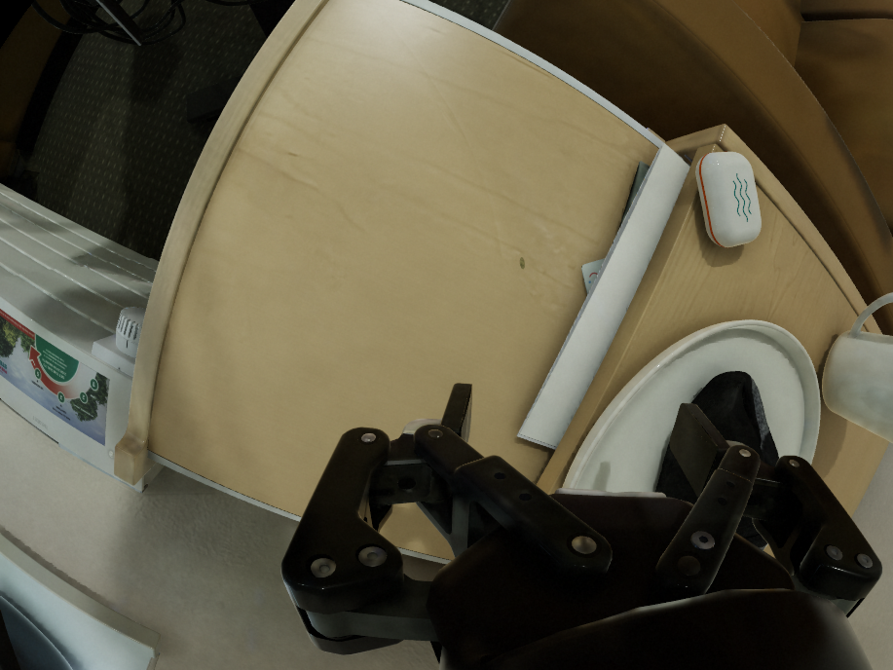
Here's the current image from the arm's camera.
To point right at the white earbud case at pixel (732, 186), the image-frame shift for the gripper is up.
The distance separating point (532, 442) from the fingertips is 0.104 meters.
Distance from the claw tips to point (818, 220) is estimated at 0.408 meters.
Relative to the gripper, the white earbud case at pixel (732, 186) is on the right.
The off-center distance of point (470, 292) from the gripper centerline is 0.052 meters to the left.
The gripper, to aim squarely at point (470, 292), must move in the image up.
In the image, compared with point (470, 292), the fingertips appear lower.
